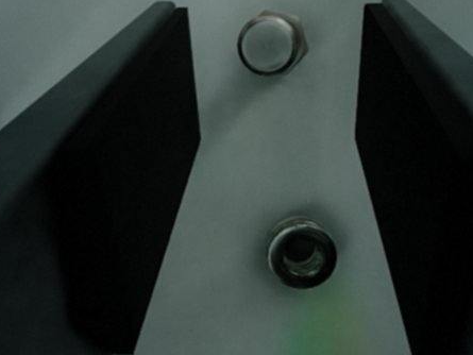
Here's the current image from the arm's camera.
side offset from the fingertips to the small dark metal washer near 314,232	1.1 cm right.
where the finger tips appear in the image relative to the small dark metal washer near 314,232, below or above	Above.
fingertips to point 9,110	9.3 cm.
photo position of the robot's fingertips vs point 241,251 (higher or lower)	Higher.
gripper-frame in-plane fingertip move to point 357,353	2.7 cm right, then 9.8 cm down.
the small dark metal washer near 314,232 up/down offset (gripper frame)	5.4 cm down.
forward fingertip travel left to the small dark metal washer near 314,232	1.7 cm.
